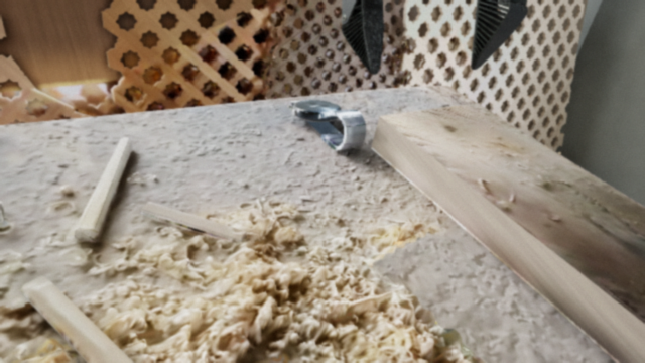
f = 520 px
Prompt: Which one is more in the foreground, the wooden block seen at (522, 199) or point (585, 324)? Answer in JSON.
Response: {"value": "point (585, 324)"}

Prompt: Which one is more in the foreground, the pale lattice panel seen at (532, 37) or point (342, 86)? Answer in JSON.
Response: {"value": "point (342, 86)"}

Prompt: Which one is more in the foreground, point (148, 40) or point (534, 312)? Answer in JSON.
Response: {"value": "point (534, 312)"}

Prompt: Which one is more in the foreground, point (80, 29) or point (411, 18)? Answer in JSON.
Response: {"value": "point (80, 29)"}

